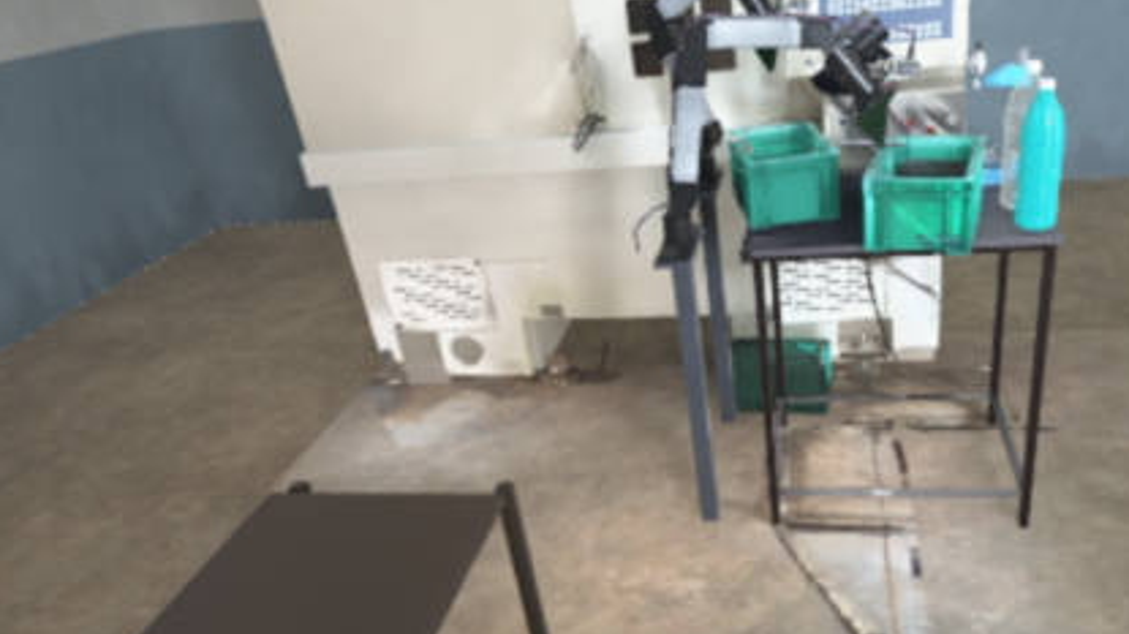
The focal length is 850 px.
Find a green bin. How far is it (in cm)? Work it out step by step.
Location: (899, 208)
Edge pixels: (865, 189), (981, 196)
Apparent size = √((981 − 865)² + (196 − 189)²) = 116 px
Real size ≈ 22.9 cm
Depth = focal length × real size ÷ apparent size = 850 × 22.9 ÷ 116 = 167.8 cm
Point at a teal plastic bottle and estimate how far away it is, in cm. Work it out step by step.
Location: (1040, 210)
Edge pixels: (1033, 230), (1046, 90)
Apparent size = √((1046 − 1033)² + (230 − 90)²) = 141 px
Real size ≈ 27.3 cm
Depth = focal length × real size ÷ apparent size = 850 × 27.3 ÷ 141 = 164.6 cm
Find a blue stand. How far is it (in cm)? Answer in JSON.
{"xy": [1013, 74], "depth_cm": 192.6}
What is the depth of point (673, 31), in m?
2.093
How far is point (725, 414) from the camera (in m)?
2.582
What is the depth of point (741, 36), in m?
1.642
